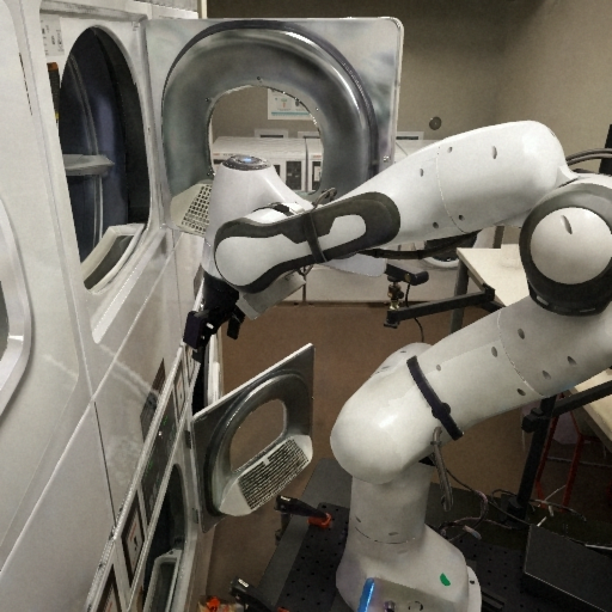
> Can you tell how far the spot at 423,534 is from the camera in centimeters? Round it. Format: JSON
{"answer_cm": 84}
> How far does the camera sit from the spot at 391,167 in centimeters? Round it. Format: JSON
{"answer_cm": 65}
> What distance is the dryer door at 238,438 from the camera at in centimeters? Round it. Format: JSON
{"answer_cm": 188}
> What distance separates the spot at 1,521 from the camera in centimeters? Round it. Format: JSON
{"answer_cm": 54}
> Compute the depth of the spot at 543,244 in camera coordinates. Use centimeters. Round it. Format: JSON
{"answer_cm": 51}
> Report the depth value at the spot at 159,533. Use centimeters. Round it. Format: JSON
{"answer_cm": 183}
> I want to know how far the spot at 335,59 is from the camera. Use centimeters. Round it. Format: JSON
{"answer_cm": 101}
> Quick one: depth of the spot at 506,594 in centimeters? Round it. Format: JSON
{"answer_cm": 93}
